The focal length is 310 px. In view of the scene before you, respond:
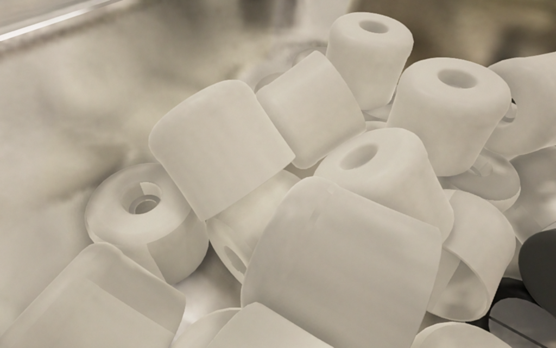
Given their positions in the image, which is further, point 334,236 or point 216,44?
point 216,44

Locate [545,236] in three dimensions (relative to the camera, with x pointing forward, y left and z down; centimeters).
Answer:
(17.6, -15.2, 3.6)

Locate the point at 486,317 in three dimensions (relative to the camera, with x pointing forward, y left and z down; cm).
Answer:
(18.3, -12.3, 8.4)

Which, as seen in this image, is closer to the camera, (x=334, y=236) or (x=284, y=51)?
(x=334, y=236)

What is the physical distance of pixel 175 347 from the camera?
0.384 feet

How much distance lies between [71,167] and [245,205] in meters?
0.087

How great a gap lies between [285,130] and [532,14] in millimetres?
197

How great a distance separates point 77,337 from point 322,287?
86 mm

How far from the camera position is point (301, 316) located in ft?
0.291

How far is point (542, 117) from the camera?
165 mm

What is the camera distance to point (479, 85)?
0.162 meters

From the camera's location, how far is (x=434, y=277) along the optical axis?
0.083 m

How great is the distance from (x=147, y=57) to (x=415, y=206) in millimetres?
152

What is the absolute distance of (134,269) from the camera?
0.133 metres

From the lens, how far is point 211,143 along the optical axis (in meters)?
0.128

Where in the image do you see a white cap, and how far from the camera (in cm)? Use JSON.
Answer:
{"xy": [219, 148], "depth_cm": 12.9}

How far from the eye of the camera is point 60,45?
0.128 meters
